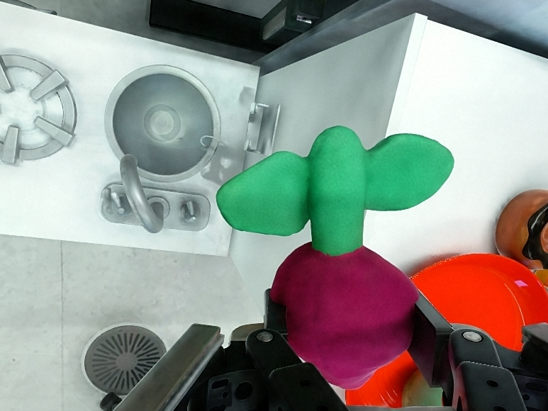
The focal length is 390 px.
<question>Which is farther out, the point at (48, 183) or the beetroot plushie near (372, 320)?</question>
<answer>the point at (48, 183)</answer>
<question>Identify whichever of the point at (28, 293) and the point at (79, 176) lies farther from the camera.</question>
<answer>the point at (28, 293)</answer>
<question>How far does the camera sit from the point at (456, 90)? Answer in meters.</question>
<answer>0.266 m</answer>
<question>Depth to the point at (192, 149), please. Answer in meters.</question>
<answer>0.606 m</answer>
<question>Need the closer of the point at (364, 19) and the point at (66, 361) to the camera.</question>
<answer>the point at (364, 19)</answer>
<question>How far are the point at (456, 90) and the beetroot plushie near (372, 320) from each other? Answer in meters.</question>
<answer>0.194 m</answer>
